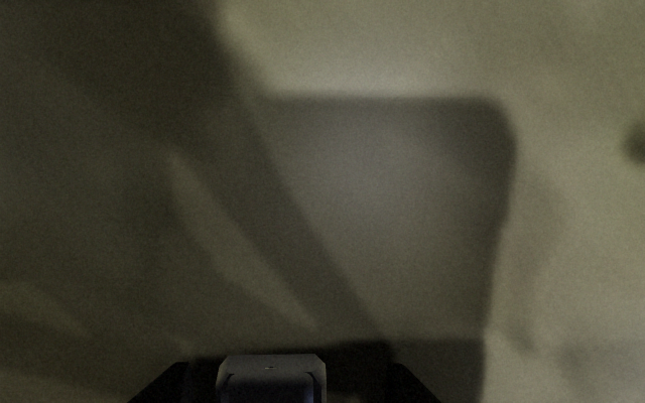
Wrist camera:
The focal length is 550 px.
the depth at the point at (393,368)? [centimeters] Use a full sentence.
The z-distance from the camera to the point at (393,368) is 10 cm.
the depth at the point at (281,357)? [centimeters] Use a full sentence.
The z-distance from the camera to the point at (281,357) is 11 cm.
the depth at the point at (169,399)? [centimeters] Use a full sentence.
The z-distance from the camera to the point at (169,399) is 9 cm.
the depth at the point at (406,384)? [centimeters] Use a full sentence.
The z-distance from the camera to the point at (406,384) is 10 cm.
the depth at the point at (236,401)? [centimeters] Use a full sentence.
The z-distance from the camera to the point at (236,401) is 10 cm.
the depth at the point at (405,392)? [centimeters] Use a full sentence.
The z-distance from the camera to the point at (405,392) is 9 cm.
